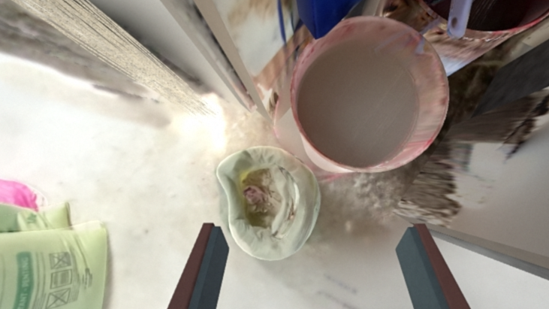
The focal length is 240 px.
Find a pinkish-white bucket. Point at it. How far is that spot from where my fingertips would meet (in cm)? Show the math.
Where the fingertips would meet: pixel (312, 214), depth ≈ 11.6 cm
Pinkish-white bucket: pixel (393, 95), depth ≈ 52.6 cm
Forward = object depth - fingertip depth = 52.6 - 11.6 = 41.0 cm
Right of the fingertips ≈ 20.5 cm
Down from the fingertips ≈ -20.6 cm
Total distance = sqrt(forward^2 + right^2 + down^2) = sqrt(41.0^2 + 20.5^2 + (-20.6)^2) = 50.3 cm
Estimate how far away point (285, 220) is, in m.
0.587
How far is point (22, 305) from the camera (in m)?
0.598
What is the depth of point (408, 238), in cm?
9.9
